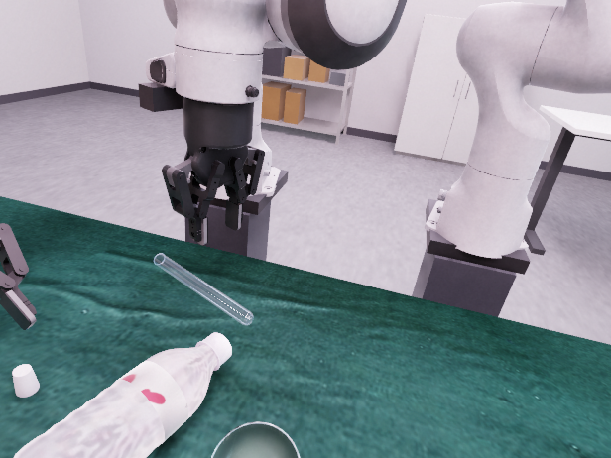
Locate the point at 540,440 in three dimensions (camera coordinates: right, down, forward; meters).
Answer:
(0.241, 0.218, 0.412)

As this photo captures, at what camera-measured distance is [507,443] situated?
40.5 centimetres

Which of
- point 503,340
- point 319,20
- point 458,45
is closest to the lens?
point 319,20

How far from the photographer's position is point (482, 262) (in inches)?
28.30

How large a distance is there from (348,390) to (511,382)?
0.202 m

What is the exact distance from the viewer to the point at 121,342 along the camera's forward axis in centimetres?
46.2

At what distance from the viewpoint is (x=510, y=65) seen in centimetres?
59.7

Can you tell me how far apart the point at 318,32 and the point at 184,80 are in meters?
0.146

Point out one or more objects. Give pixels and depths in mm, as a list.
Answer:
- clear plastic bottle (145, 406): 325 mm
- white stopper (24, 380): 379 mm
- test tube (233, 309): 509 mm

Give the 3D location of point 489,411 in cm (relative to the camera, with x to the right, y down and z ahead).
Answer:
(20.0, 20.0, 43.7)

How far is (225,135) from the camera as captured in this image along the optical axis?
1.358 feet

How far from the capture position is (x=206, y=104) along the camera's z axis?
0.397 metres

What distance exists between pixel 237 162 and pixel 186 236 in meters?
0.435

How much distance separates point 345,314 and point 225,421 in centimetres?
22.2

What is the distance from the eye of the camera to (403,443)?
0.391 m

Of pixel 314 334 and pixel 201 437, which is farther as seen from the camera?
pixel 314 334

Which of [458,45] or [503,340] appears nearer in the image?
[503,340]

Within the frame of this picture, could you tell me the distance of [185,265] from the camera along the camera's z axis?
2.010 feet
